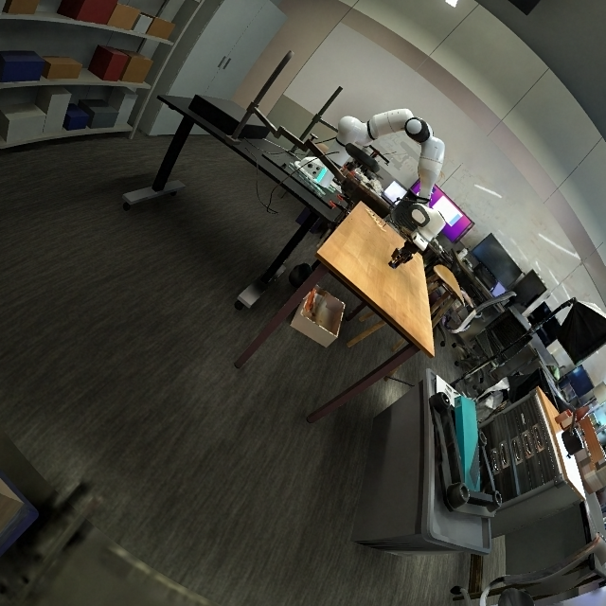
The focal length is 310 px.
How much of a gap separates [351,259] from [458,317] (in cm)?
227.2

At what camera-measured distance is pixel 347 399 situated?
1371mm

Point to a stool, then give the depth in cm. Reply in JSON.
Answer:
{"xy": [446, 273], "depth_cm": 207.2}

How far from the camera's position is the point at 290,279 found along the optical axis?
88.66 inches

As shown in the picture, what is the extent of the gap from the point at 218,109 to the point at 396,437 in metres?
1.96

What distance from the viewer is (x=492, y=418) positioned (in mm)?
1645

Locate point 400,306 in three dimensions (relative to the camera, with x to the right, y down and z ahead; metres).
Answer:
(0.390, 0.013, 1.188)

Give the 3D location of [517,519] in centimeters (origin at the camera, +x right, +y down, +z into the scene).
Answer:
(120.3, 121.3, 110.7)

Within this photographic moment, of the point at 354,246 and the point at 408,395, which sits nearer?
the point at 354,246

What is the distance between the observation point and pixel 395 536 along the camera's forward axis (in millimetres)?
962

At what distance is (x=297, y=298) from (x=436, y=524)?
3.544 ft

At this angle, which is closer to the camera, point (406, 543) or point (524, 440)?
point (406, 543)

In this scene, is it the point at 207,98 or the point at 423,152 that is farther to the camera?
the point at 207,98

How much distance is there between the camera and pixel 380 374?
1251 mm

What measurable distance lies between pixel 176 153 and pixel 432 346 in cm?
183.6

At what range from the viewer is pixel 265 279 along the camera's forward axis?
6.182 feet

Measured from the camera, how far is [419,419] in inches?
55.35

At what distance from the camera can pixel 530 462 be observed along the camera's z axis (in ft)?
3.80
